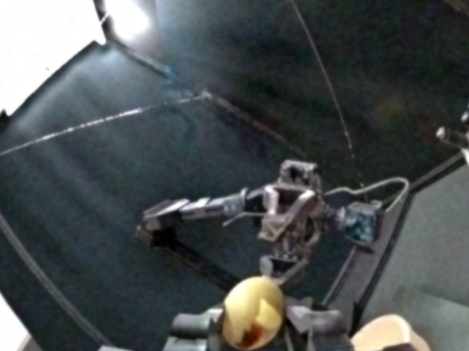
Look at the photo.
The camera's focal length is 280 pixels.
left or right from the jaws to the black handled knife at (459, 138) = right
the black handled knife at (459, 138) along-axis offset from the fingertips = 3.8 cm
